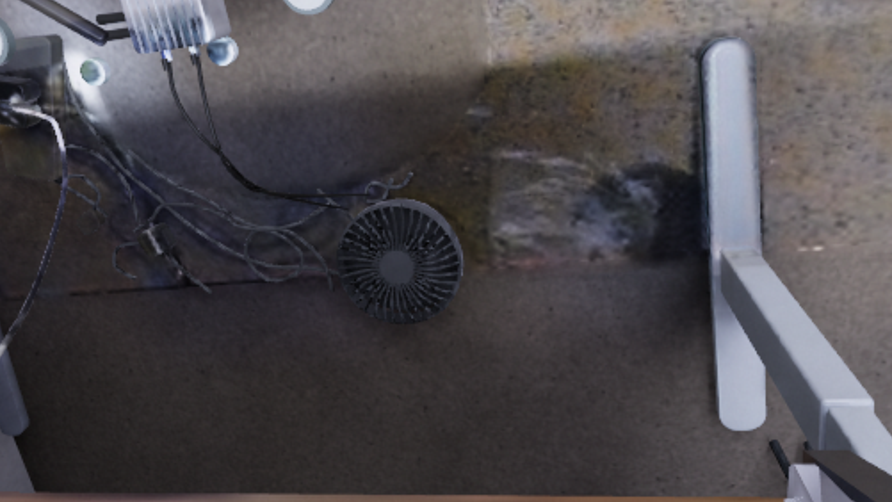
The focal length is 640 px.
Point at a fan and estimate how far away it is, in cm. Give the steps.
Position in the image: (381, 250)
Opposite edges: (336, 261), (462, 261)
Size in the image = 462 - 336 = 126 px
Actual size ≈ 21.1 cm
Distance from the camera = focal length × actual size / size in the image = 640 × 21.1 / 126 = 107.2 cm
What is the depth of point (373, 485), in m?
1.309
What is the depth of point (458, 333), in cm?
115.8
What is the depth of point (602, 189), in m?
1.027
